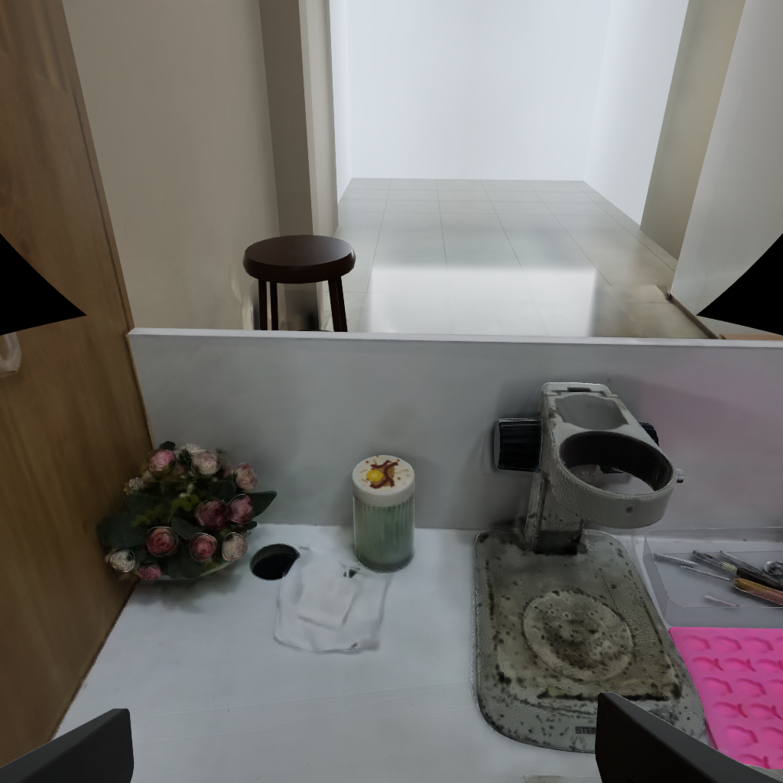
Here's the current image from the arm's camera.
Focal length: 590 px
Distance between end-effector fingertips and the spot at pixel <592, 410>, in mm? ~446 mm.
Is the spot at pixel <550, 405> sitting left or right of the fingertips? Right.
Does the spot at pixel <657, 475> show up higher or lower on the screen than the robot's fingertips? Higher.
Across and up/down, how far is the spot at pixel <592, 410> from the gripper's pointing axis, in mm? Right 182 mm; down 21 mm.
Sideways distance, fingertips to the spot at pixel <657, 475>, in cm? Right 21.6 cm.
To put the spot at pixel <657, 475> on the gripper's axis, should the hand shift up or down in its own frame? Down.
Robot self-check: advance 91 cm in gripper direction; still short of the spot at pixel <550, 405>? No.
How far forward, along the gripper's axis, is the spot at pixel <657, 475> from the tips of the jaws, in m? ~0.348 m.
